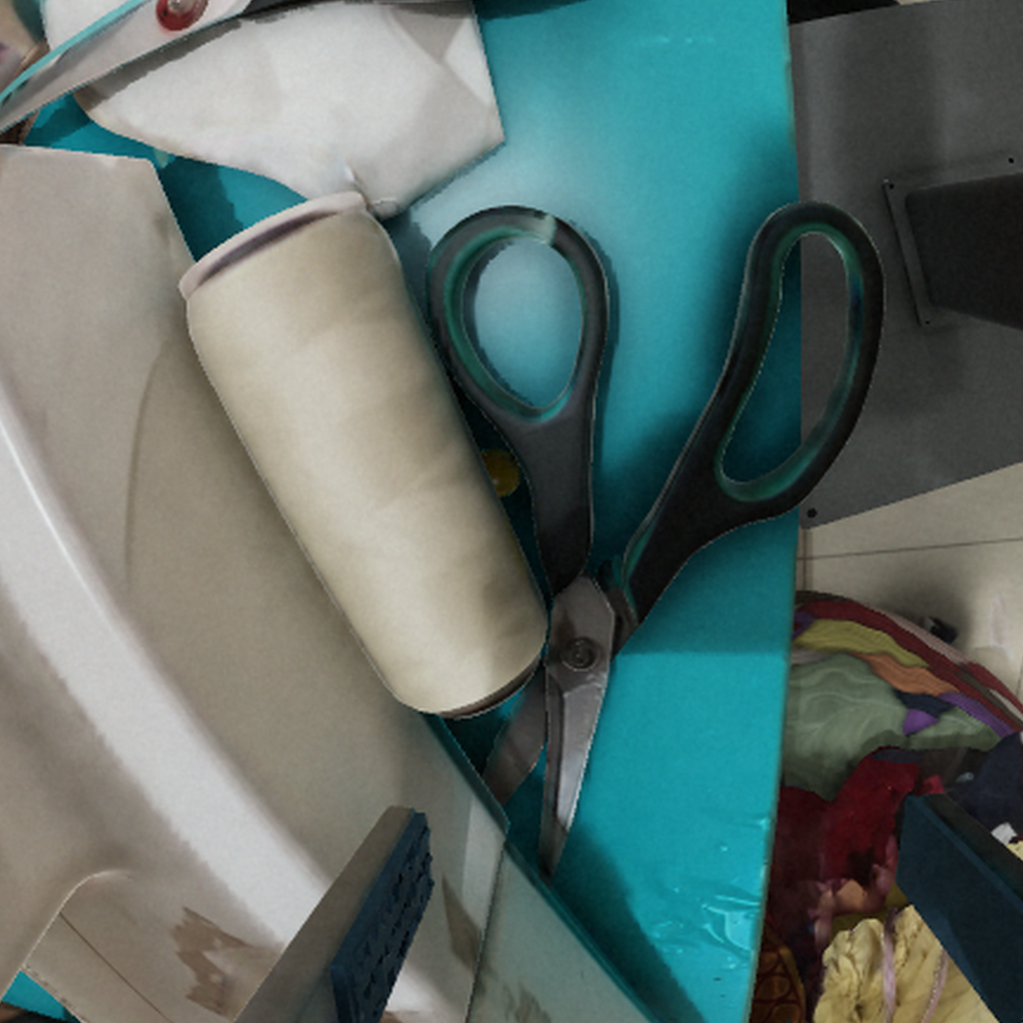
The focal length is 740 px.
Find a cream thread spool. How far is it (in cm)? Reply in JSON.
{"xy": [324, 431], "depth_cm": 15.3}
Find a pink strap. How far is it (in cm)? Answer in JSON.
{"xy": [894, 988], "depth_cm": 57.4}
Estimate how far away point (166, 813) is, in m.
0.13
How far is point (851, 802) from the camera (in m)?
0.78
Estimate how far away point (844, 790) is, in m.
0.79
